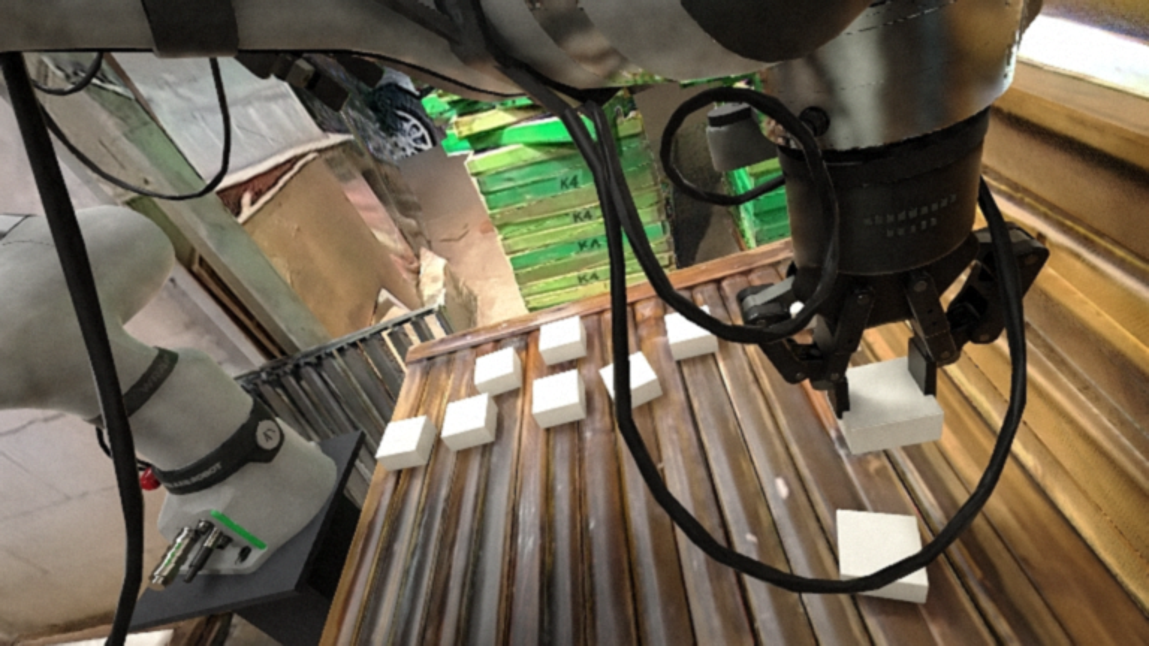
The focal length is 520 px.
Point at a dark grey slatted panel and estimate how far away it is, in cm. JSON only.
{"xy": [416, 317], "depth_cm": 89.5}
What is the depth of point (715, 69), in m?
0.124
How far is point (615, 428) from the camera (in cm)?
51.0
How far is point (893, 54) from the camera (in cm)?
16.5
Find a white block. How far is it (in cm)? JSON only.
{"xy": [896, 411], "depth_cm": 30.2}
